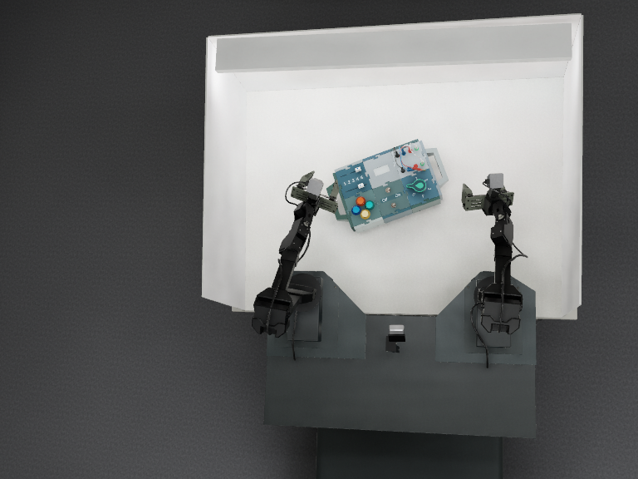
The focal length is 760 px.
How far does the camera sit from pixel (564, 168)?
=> 2.46 meters
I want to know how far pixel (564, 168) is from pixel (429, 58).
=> 0.62 meters
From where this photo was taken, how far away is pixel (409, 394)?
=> 2.39 meters
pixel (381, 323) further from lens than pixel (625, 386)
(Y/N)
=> N
